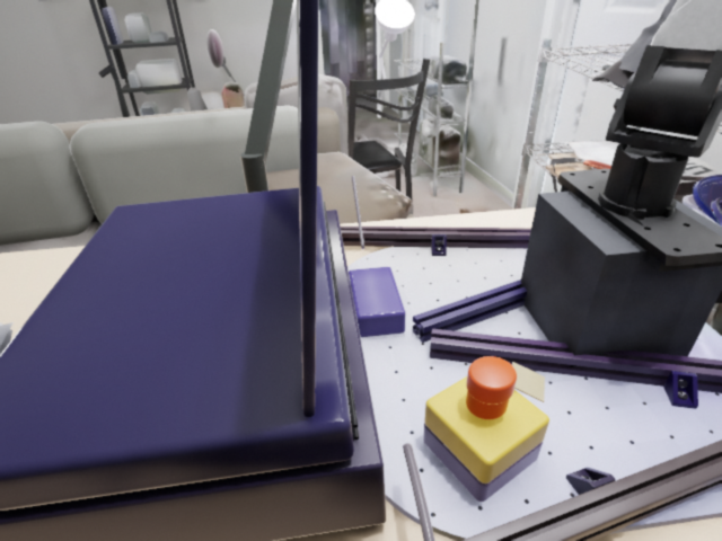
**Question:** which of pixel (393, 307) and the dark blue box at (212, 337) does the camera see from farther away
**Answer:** Pixel (393, 307)

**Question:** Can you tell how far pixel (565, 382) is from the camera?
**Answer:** 48.7 centimeters

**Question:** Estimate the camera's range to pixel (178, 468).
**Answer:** 30.1 centimeters

